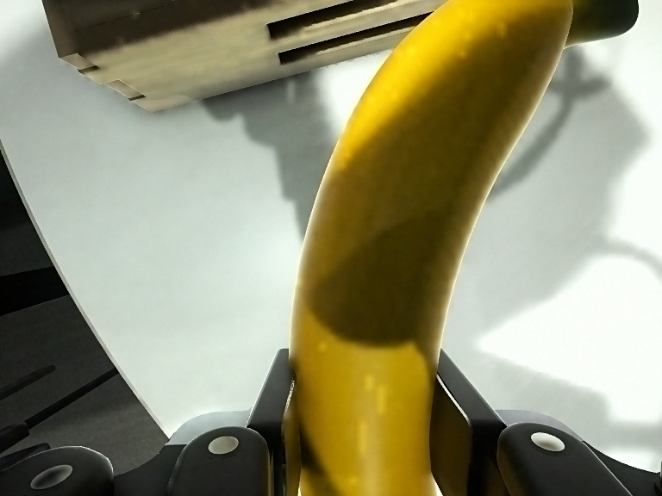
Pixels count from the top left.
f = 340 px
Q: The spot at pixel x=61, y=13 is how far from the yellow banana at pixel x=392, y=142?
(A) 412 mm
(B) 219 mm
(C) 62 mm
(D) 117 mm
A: D
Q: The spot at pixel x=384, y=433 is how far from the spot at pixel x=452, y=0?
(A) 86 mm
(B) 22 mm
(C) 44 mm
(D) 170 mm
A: A
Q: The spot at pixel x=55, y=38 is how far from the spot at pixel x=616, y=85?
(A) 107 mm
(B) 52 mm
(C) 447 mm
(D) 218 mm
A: D
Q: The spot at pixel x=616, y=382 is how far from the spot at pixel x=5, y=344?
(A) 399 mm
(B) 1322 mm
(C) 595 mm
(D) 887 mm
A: B
